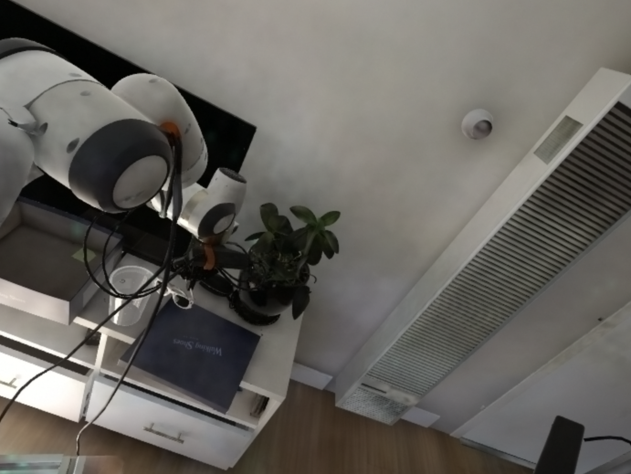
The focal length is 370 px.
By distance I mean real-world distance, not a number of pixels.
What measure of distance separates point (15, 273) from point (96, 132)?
941 mm

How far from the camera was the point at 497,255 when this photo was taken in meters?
1.223

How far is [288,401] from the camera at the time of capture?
1.788 meters

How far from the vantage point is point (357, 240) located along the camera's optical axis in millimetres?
1417

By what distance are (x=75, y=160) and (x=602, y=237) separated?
4.553ft

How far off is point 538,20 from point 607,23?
0.182m

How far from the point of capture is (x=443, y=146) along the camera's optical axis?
3.922 feet

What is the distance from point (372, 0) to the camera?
3.287 feet

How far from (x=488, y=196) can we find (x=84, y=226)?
131.5cm

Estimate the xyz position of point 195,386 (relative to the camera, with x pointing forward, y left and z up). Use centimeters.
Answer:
(97.7, 31.8, -40.1)

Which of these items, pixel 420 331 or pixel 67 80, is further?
pixel 420 331

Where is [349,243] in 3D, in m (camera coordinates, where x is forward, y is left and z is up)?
(1.427, -0.133, -0.026)

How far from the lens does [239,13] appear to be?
1.045 metres

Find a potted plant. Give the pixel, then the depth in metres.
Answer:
(275, 290), 1.129 metres

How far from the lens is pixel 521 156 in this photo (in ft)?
3.909

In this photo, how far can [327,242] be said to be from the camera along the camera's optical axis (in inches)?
40.10

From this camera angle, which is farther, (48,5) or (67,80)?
(48,5)

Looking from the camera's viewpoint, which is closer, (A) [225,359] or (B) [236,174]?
(B) [236,174]
